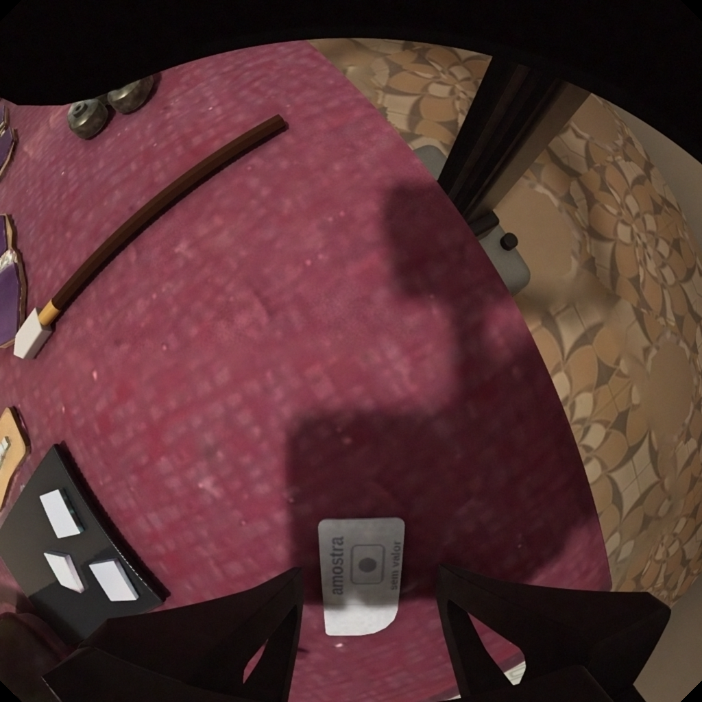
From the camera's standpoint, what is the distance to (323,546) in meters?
0.099

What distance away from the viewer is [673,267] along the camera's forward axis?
943 millimetres

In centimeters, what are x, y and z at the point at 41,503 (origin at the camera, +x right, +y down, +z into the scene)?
(-14.3, 7.0, 9.3)

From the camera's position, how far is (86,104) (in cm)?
9.7

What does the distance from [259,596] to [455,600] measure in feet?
0.180

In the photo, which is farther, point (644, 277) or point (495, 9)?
point (644, 277)

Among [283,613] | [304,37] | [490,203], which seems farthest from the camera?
[490,203]

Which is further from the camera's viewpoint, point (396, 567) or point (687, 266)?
point (687, 266)

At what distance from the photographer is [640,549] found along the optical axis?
0.852m

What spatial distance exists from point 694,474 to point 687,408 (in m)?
0.358

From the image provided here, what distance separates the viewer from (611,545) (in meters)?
0.857

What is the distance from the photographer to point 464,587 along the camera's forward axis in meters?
0.069

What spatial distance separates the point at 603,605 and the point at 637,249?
150.8cm

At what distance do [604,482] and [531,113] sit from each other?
3.882 feet

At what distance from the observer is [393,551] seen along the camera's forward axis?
3.89 inches

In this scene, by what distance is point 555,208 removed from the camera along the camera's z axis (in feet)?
3.109

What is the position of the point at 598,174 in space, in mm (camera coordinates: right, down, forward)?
(1027, -732, 966)
